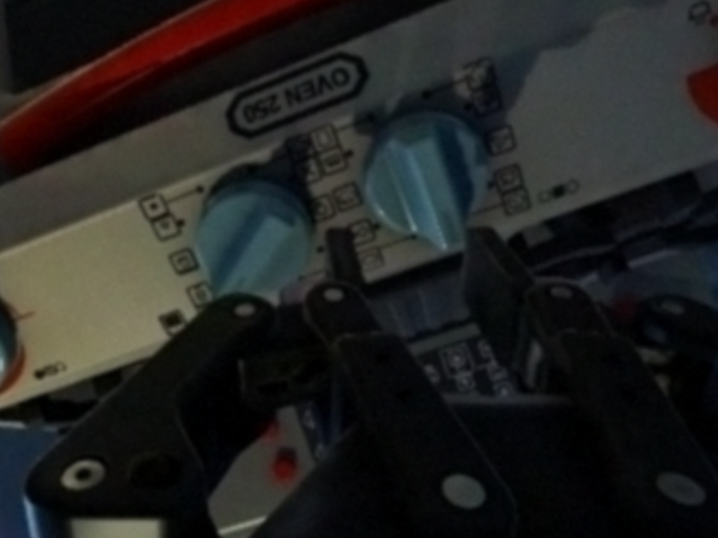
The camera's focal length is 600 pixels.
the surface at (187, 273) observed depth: 21 centimetres
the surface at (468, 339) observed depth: 39 centimetres
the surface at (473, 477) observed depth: 8 centimetres
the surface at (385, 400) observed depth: 9 centimetres
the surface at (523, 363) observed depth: 14 centimetres
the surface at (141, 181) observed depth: 20 centimetres
